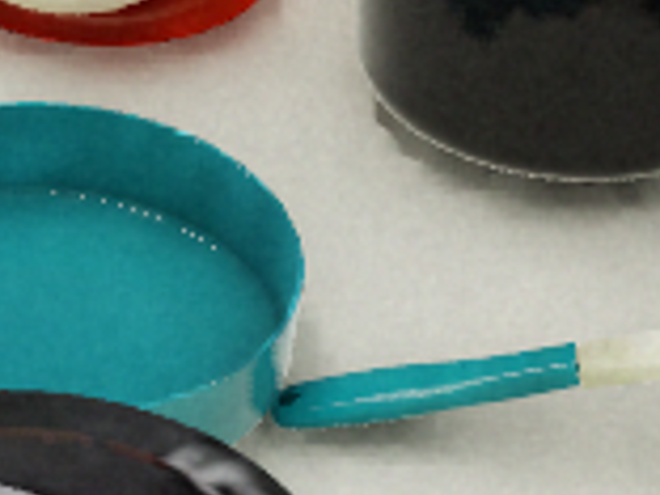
The slotted utensil at pixel 382,395 from the spot at 179,370, distance, in cm? Leave out the unit.
Answer:
4.8
need distance the spot at 564,442 to the spot at 255,230
Report lengths in cm. Leave out the unit.
Answer:
8.7
I want to know how far the spot at 640,19 is from the spot at 52,332. Report lengths in cm. Leave out the unit.
Answer:
15.2
Please tell me the depth of the slotted utensil at pixel 382,395 as seen from the camera. Report lengths in cm. Leave out the unit.
Answer:
92.6
Checking: how far is the spot at 564,442 from my camera right now, in cm? Leave out the unit.
Answer:
94.2
What's the z-distance of the spot at 594,14 from the camera, in cm? Leave out the unit.
Answer:
96.7
